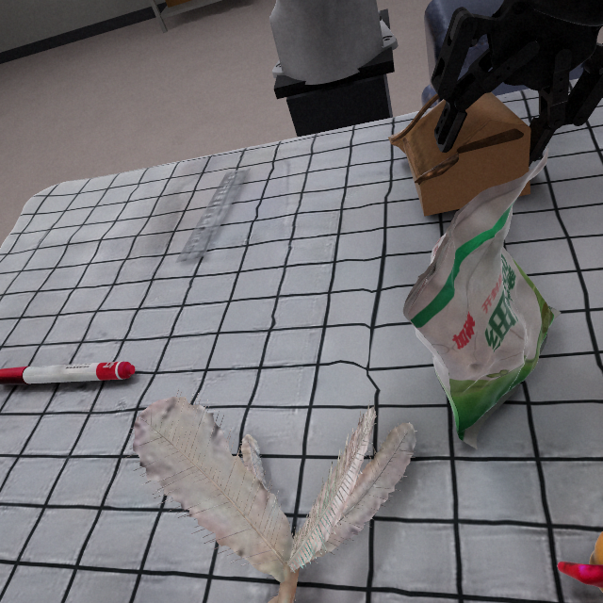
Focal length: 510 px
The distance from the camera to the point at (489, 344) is 258 mm.
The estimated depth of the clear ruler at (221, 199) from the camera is 584 mm.
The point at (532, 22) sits 368 mm from the camera.
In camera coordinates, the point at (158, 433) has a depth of 254 mm.
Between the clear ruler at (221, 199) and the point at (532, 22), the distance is 346 mm.
